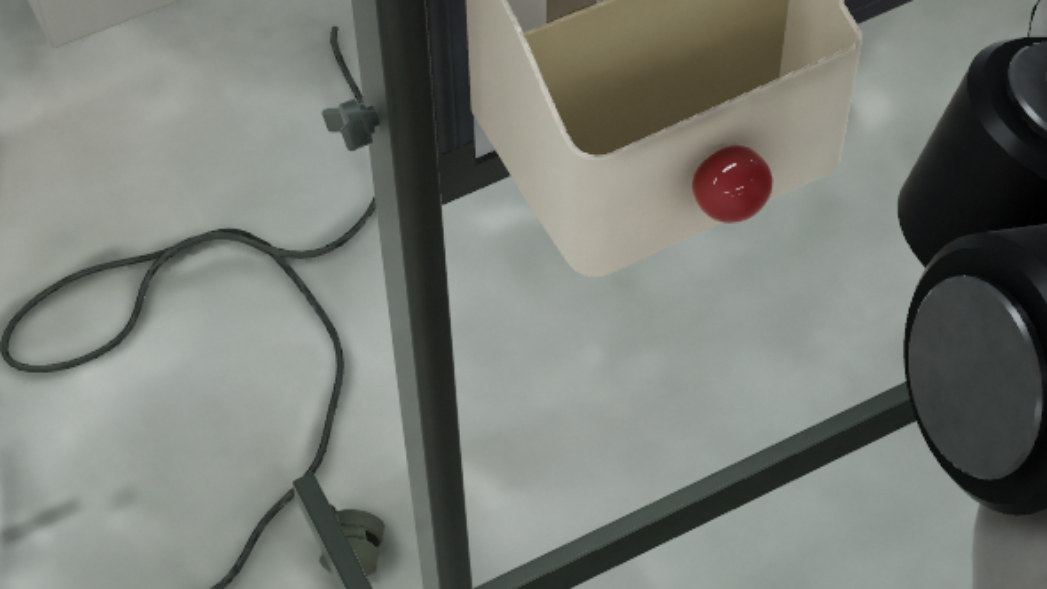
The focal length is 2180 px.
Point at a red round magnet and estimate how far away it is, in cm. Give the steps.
Location: (749, 185)
Opposite edges: (699, 207), (766, 163)
Apparent size = √((766 - 699)² + (207 - 163)²) = 80 px
Physical size ≈ 3.0 cm
Depth = focal length × physical size / apparent size = 2180 × 3.0 / 80 = 81.8 cm
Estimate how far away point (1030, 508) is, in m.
0.484
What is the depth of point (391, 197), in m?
0.935
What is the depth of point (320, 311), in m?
1.893
